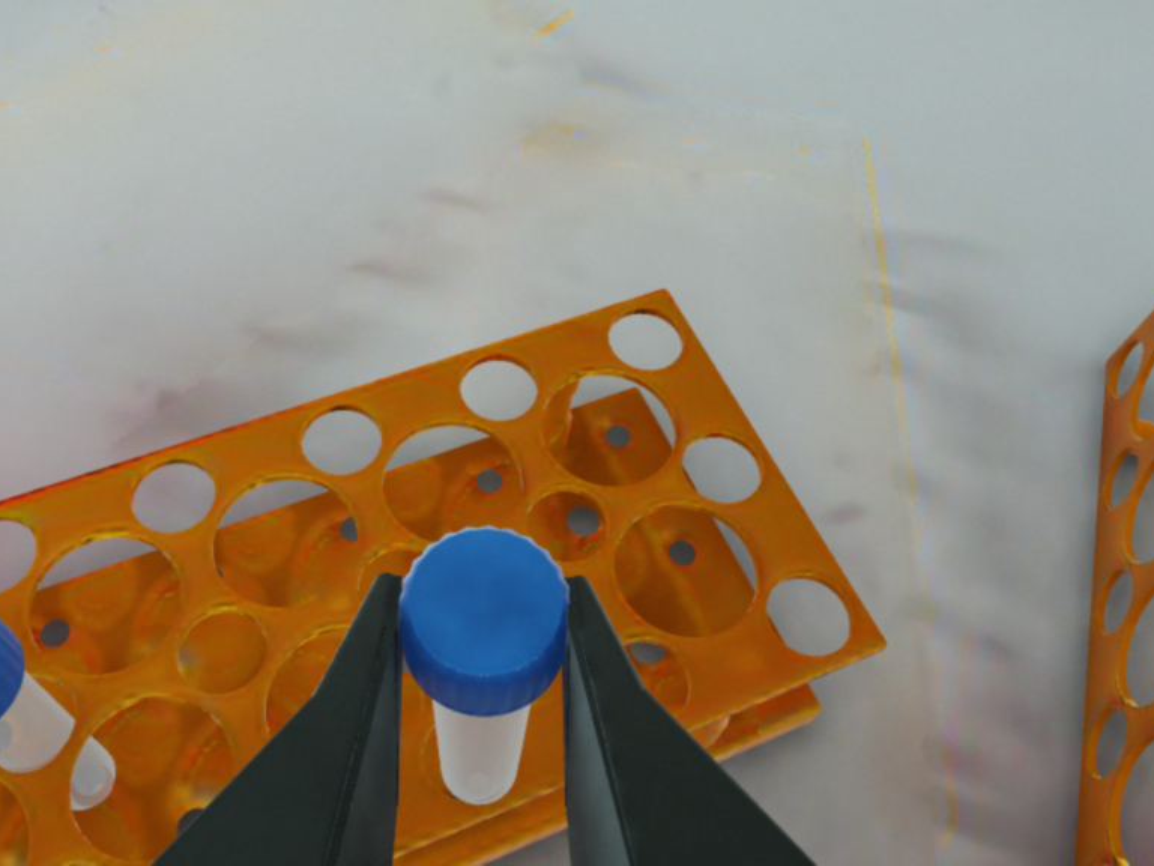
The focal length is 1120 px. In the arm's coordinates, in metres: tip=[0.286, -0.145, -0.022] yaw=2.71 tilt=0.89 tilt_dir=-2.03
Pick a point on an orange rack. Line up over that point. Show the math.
Orange rack: at (1096, 821)
Going straight down, the gripper lands at: (467, 797)
Error right in the picture ≈ 0.149 m
Error up in the picture ≈ 0.007 m (measured in the arm's xy plane; from this camera angle, the point appears below the landing spot)
Picture right, in the arm's axes = (cos(yaw), sin(yaw)) = (cos(2.71), sin(2.71)) = (-0.908, 0.418)
Picture up, in the arm's axes = (-sin(yaw), cos(yaw)) = (-0.418, -0.908)
Move = error right × picture right + error up × picture up = 0.149 × (-0.908, 0.418) + 0.007 × (-0.418, -0.908) = (-0.138, 0.056) m
Goal = tip + move = (0.286, -0.145) + (-0.138, 0.056) = (0.148, -0.089) m
Length of the move = √((-0.138)² + 0.056²) = 0.149 m
Lined up already (within 0.02 m)? 0.149 ≥ 0.02, so no
